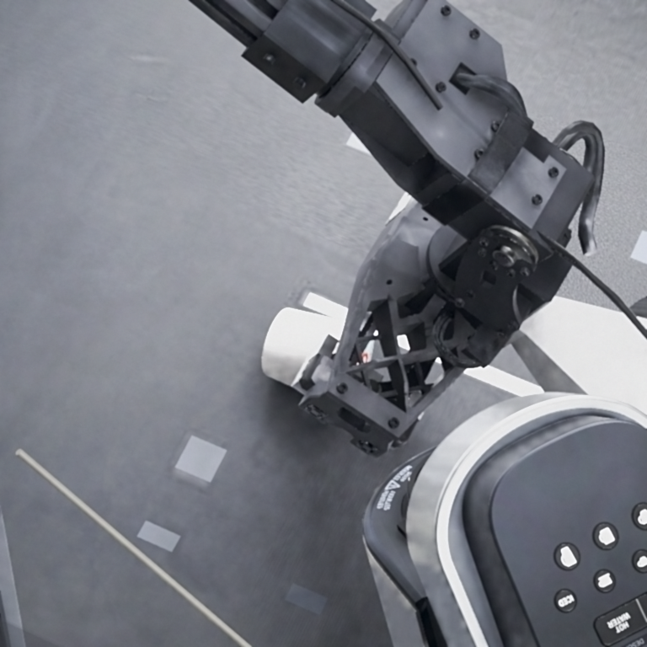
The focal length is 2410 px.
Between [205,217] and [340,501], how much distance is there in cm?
18.3

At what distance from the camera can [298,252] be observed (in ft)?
4.279

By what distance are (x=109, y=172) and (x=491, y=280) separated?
1.047ft

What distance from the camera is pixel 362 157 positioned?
1.335 metres

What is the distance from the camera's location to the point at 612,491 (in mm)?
833

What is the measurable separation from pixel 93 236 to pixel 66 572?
196mm

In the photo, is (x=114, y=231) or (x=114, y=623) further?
(x=114, y=231)

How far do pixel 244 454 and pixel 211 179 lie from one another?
16.8 centimetres

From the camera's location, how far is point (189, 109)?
4.414 feet

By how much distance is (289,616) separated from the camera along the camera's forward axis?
1202 mm

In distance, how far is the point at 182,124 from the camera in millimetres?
1340

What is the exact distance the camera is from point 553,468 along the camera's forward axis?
831 mm

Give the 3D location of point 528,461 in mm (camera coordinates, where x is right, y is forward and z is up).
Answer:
(71, 830, -47)

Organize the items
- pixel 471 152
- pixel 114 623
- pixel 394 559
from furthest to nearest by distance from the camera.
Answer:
pixel 114 623 > pixel 471 152 > pixel 394 559

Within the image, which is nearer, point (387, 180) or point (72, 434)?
point (72, 434)

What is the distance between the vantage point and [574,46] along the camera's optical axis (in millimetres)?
1379

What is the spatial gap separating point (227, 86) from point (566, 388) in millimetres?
338

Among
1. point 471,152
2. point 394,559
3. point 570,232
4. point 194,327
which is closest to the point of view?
point 394,559

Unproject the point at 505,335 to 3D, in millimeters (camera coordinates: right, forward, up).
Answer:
(82, 1085, -5)

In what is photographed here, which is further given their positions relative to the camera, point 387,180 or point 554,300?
point 387,180

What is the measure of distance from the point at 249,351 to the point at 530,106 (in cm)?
22.4

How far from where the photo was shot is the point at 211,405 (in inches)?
49.48

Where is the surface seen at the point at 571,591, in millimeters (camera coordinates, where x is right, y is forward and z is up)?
(85, 824, -92)
